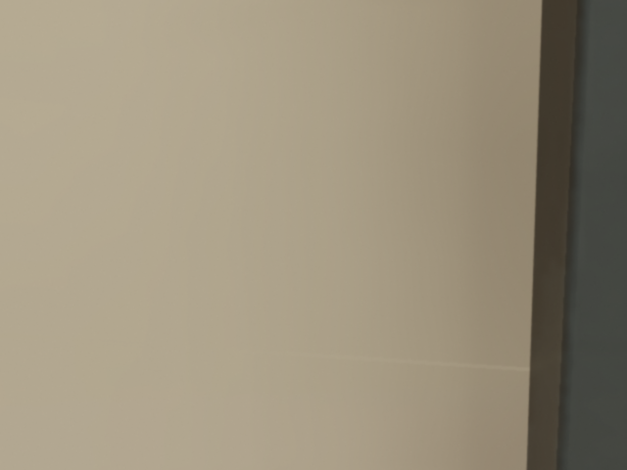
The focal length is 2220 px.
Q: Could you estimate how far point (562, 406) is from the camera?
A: It's 40.5 cm away.
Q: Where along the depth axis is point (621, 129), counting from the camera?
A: Roughly 36.6 cm from the viewpoint.
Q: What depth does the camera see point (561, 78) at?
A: That's 36.5 cm.
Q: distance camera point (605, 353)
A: It's roughly 39.8 cm from the lens.
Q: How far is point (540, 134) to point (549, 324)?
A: Around 3.8 cm, point to point.
